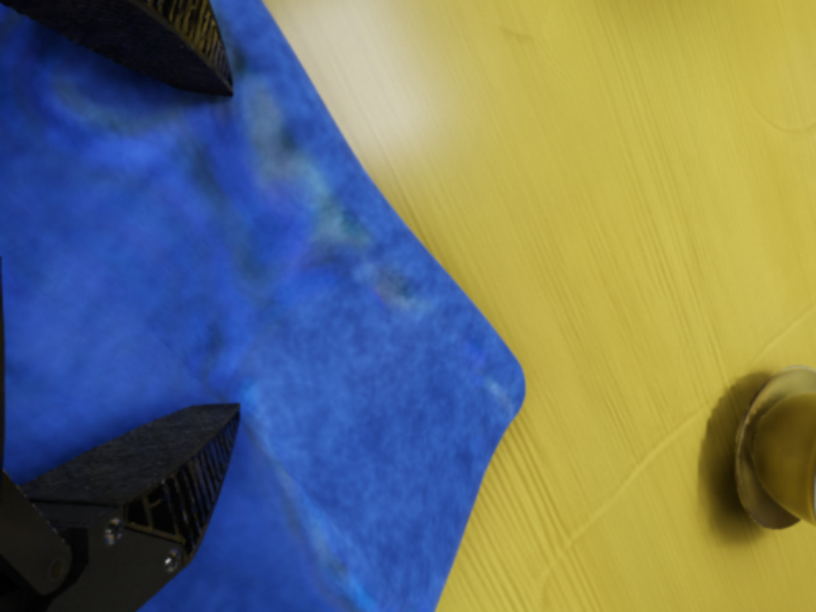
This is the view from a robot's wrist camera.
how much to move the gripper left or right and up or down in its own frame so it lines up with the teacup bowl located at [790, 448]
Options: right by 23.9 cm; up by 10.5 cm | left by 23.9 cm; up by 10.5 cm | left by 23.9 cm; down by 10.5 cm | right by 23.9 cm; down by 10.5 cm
right by 23.9 cm; down by 10.5 cm
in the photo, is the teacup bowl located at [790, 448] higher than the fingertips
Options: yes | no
no
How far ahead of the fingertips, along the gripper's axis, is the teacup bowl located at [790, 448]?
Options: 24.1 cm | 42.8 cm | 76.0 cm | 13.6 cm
13.6 cm
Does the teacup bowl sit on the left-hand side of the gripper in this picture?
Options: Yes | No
No
